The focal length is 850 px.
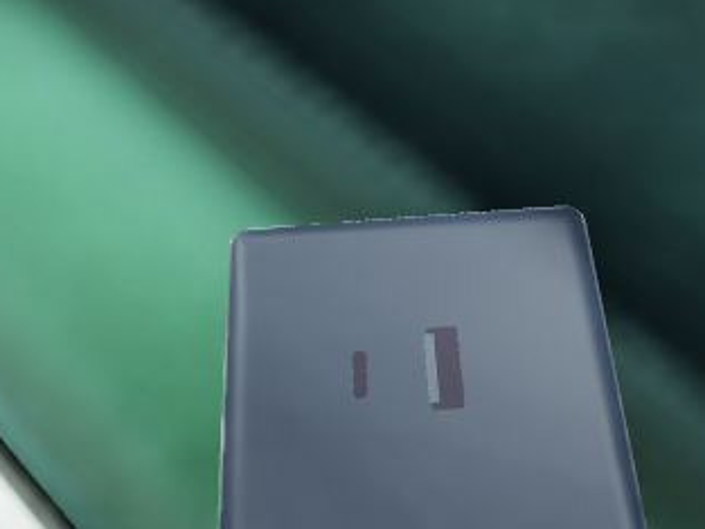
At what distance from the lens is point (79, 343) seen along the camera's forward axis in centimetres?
19.4

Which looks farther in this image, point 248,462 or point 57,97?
point 57,97

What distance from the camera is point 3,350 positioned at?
195 mm

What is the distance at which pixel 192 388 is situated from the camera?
0.611 feet

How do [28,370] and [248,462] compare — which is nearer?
[248,462]

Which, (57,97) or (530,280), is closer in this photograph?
(530,280)

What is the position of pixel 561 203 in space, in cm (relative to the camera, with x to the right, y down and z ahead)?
(5.0, -1.5, 20.0)

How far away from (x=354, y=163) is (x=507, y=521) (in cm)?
11.8

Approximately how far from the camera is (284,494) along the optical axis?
11.5 centimetres

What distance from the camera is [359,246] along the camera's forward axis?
132 mm

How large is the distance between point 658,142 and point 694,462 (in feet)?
0.265

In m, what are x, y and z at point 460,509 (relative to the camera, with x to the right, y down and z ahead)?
(0.014, 0.032, 0.111)

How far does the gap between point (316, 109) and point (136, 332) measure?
0.071 meters

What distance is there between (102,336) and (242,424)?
3.31 inches

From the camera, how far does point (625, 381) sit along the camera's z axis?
0.583 ft

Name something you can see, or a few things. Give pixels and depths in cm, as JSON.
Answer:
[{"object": "black cube", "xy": [453, 374], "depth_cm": 12.0}]

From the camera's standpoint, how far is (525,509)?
4.35 inches

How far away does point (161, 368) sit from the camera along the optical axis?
189mm
